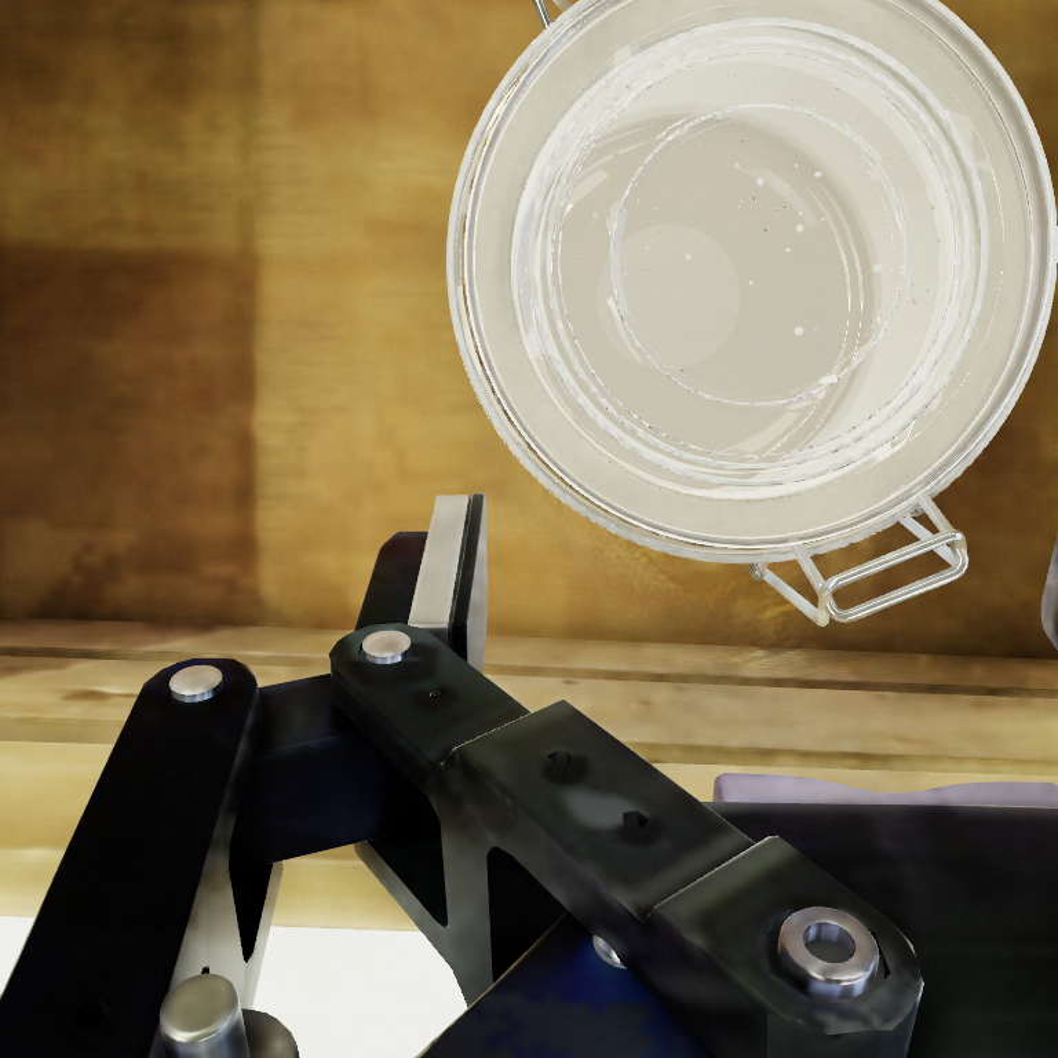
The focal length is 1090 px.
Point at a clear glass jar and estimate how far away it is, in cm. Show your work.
Position in the image: (686, 204)
Opposite edges: (450, 313), (1049, 313)
Size in the image = 1049 − 450 = 599 px
True size ≈ 8.9 cm
Depth = focal length × true size ÷ size in the image = 1090 × 8.9 ÷ 599 = 16.2 cm
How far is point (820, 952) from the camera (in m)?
0.070
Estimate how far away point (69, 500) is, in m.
0.269
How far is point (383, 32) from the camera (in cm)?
25.5
